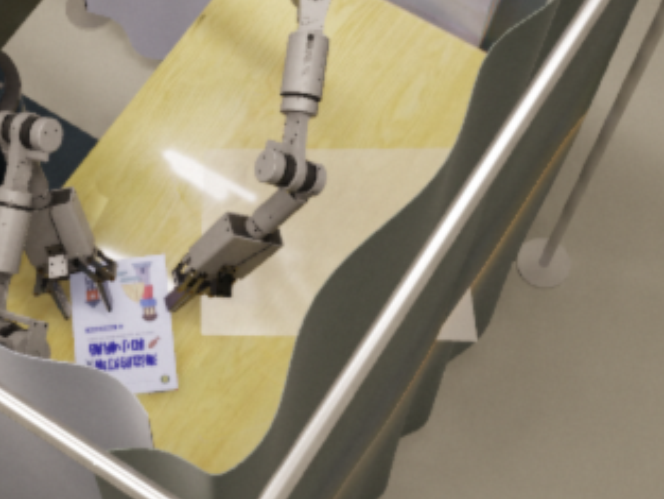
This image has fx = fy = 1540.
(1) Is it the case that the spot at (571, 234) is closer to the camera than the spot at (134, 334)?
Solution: no
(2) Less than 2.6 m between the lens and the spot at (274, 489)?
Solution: yes
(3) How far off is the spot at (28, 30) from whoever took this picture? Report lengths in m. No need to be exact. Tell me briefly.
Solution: Maybe 3.3 m.
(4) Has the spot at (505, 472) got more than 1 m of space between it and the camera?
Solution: yes
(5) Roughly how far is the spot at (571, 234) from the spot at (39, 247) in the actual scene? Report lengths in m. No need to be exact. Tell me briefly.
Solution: Around 1.4 m, point to point.
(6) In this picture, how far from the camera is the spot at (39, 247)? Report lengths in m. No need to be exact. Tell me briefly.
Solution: 2.2 m, roughly.
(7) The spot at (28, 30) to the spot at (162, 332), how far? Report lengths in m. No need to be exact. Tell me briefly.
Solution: approx 1.3 m
